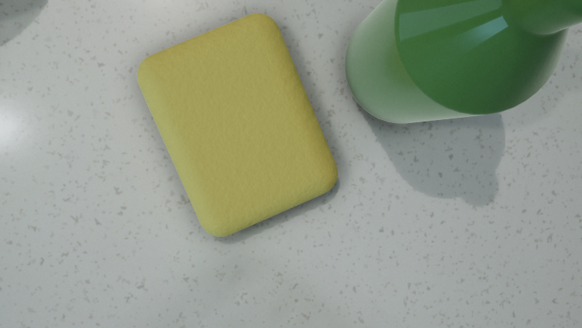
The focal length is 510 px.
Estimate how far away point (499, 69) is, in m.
0.175
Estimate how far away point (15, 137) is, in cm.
29.2
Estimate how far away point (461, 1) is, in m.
0.171
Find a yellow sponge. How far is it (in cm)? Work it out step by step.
Location: (248, 131)
Edge pixels: (199, 34), (276, 214)
Span in pixels = √((276 − 199)² + (214 − 34)²) = 196 px
Actual span ≈ 10.7 cm
Distance from the camera = focal length × actual span ÷ span in pixels = 510 × 10.7 ÷ 196 = 27.8 cm
